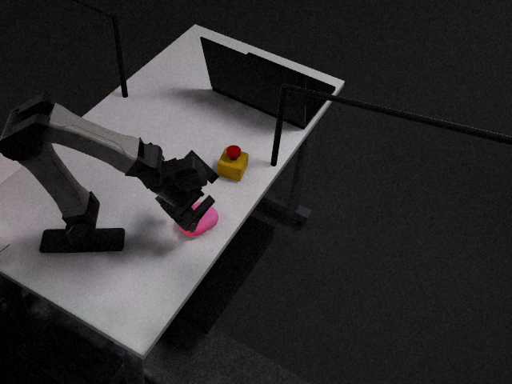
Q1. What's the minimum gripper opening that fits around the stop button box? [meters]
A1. 0.08 metres

